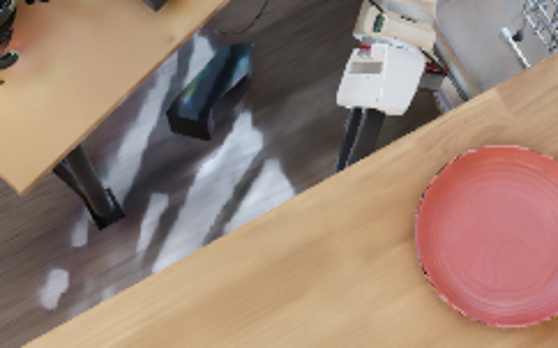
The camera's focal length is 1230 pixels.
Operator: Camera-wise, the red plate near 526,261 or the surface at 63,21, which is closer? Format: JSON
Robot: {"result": "red plate near 526,261"}
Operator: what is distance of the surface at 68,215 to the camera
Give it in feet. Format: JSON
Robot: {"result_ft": 7.4}
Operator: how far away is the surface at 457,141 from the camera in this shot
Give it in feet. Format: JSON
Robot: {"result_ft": 4.3}
